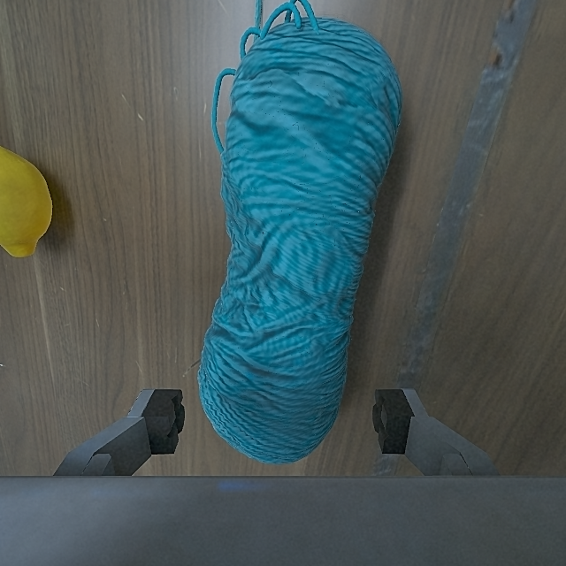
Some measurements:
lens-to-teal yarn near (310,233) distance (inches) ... 7.0
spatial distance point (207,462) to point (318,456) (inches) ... 5.0
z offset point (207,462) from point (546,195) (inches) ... 6.4
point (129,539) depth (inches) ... 3.1
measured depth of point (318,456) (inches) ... 14.7
